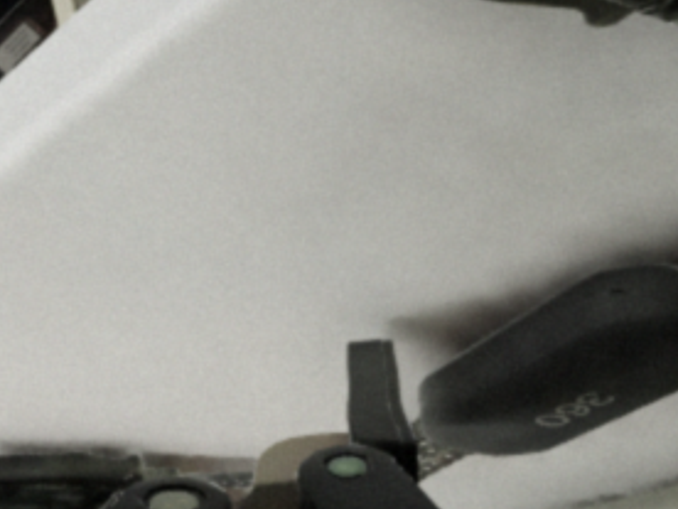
Prompt: Quick check: how far is the spot at x=1, y=281 from the spot at x=669, y=252 in mm?
Response: 93

Prompt: What's the distance from my viewpoint to the spot at x=325, y=406 in mm?
Response: 189

Prompt: Distance of the spot at x=598, y=99 from the lens in mm?
Response: 114

Prompt: Would you say the spot at x=327, y=77 lies more than 44 millimetres from where the camera is?
Response: yes

